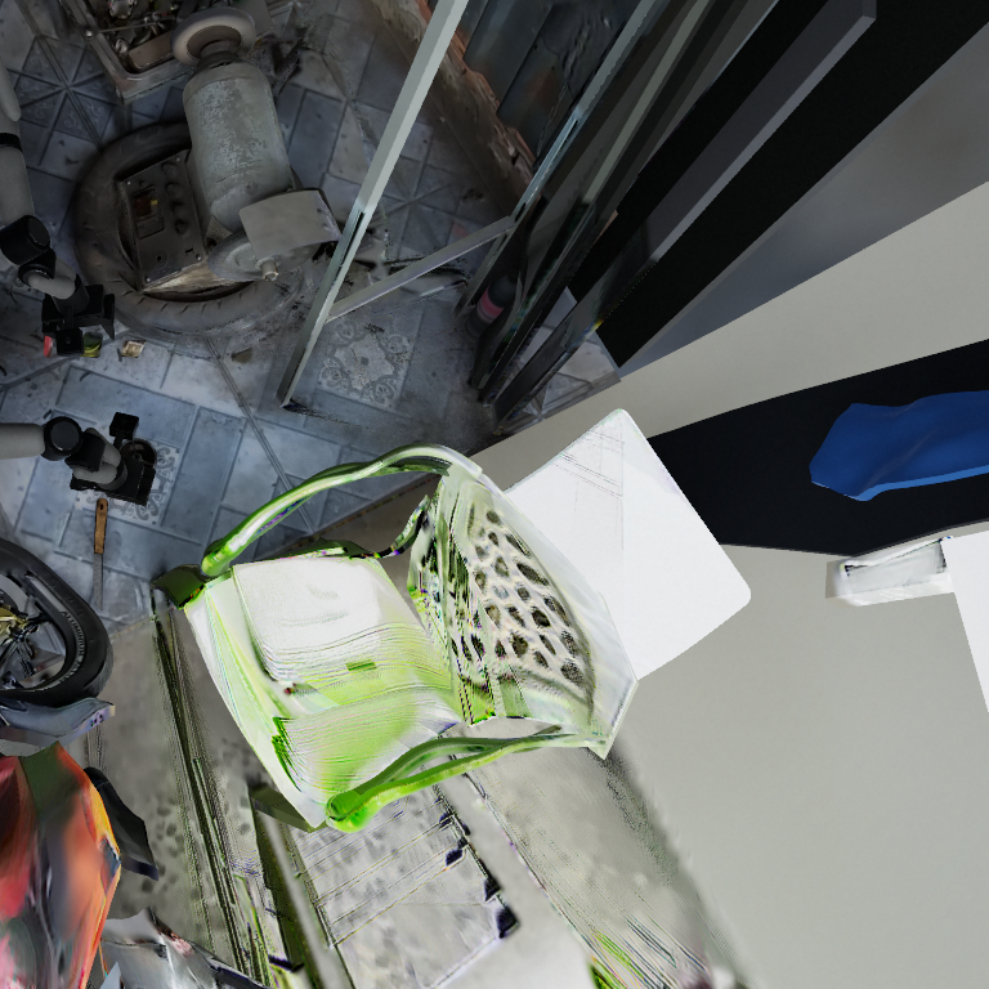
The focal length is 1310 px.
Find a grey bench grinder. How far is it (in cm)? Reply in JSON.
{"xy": [213, 184], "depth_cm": 213.4}
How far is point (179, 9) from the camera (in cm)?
243.5
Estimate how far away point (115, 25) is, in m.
2.42
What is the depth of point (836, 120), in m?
1.77
